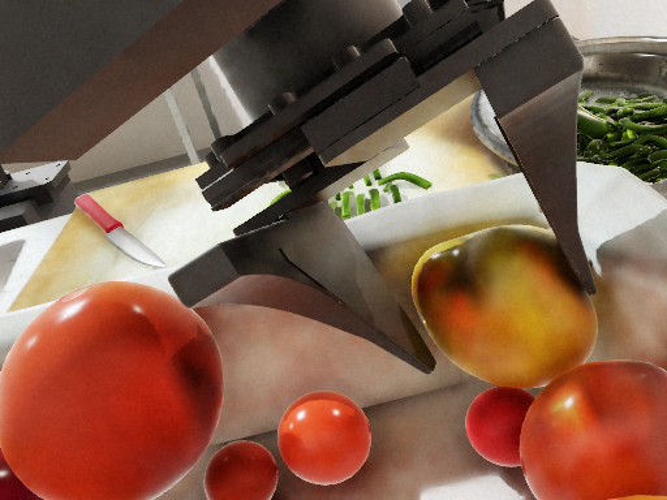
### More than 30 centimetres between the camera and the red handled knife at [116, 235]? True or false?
True.

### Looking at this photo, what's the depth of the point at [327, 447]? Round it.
~24 centimetres.

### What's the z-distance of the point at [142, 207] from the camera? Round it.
~58 centimetres.

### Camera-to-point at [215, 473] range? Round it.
~25 centimetres.

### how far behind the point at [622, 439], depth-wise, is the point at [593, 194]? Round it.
~6 centimetres.

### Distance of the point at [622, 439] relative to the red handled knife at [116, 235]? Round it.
~45 centimetres.

